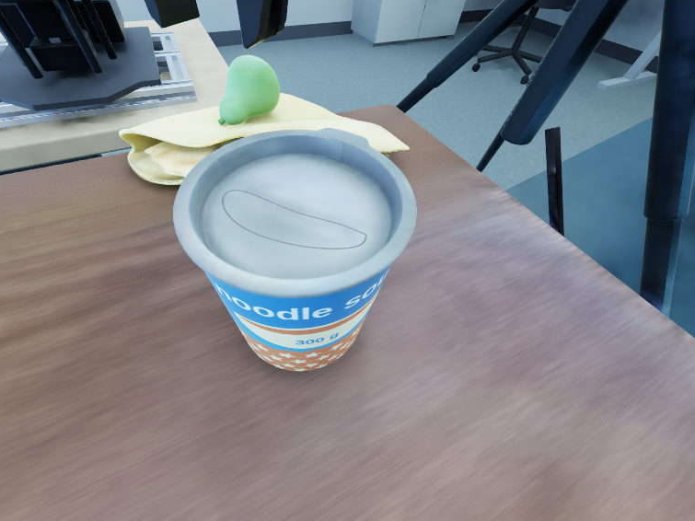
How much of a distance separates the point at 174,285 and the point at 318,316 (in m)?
0.108

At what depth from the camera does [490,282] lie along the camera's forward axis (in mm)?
166

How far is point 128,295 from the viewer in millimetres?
132

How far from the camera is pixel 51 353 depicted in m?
0.112

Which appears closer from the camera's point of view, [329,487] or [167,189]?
[329,487]

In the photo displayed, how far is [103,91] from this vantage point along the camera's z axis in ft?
0.780

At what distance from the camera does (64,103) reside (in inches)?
8.72

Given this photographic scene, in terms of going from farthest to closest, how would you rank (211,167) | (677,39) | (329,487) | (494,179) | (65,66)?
(494,179)
(65,66)
(677,39)
(329,487)
(211,167)

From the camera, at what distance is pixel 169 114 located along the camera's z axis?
0.890 ft

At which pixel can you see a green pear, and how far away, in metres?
(258,79), 0.183 metres

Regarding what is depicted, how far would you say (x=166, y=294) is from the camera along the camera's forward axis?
13.5 cm

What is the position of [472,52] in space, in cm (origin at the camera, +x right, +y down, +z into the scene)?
(9.4, -16.2, 21.6)

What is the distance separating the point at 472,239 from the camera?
18.3 cm

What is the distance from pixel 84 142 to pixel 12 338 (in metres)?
0.229

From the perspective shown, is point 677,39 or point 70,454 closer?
point 70,454

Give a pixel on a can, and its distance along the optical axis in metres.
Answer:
(304, 211), 0.081 metres

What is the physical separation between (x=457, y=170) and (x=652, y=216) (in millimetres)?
110

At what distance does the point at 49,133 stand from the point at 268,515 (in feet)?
1.191

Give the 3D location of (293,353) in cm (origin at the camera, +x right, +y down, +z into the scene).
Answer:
(-2.1, 3.2, 9.8)
